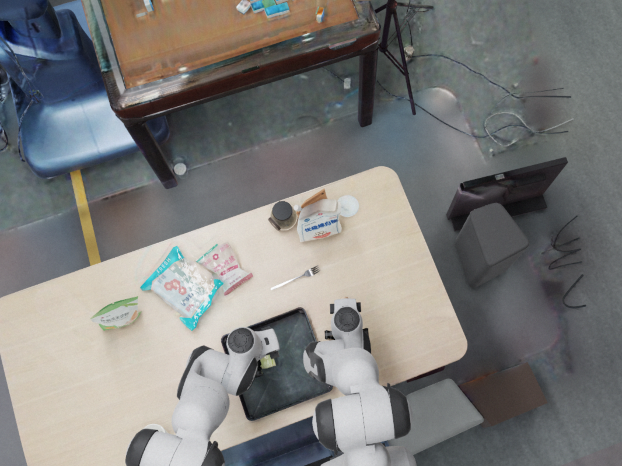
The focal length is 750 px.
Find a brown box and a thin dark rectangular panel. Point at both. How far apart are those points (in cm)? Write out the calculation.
Brown box: pixel (502, 386), depth: about 286.0 cm
Thin dark rectangular panel: pixel (524, 192), depth: about 302.9 cm
Difference in the image plane: about 76.5 cm
Depth difference = 302.9 - 286.0 = 16.9 cm
Total distance = sqrt(difference in the image plane^2 + depth difference^2) = sqrt(76.5^2 + 16.9^2) = 78.3 cm
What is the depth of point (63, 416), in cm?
228.1
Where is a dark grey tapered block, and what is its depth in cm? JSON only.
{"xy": [500, 239], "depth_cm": 280.3}
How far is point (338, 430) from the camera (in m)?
1.593
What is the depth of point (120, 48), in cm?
260.9
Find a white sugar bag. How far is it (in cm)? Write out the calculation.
Pixel: (322, 224)
Edges: (297, 223), (338, 215)
Apparent size = sqrt((338 - 297)^2 + (223 - 215)^2) = 42 px
True size: about 13.5 cm
Distance = focal length * true size / apparent size = 750 * 13.5 / 42 = 241.1 cm
